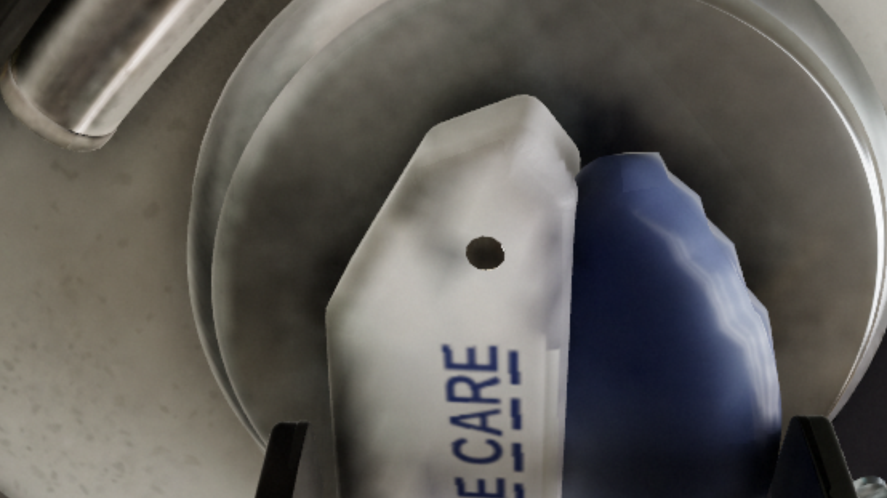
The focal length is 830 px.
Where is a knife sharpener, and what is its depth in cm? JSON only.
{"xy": [556, 441], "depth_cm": 12.9}
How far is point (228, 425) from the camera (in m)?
0.207
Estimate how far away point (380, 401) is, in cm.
12.8
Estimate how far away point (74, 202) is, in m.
0.177
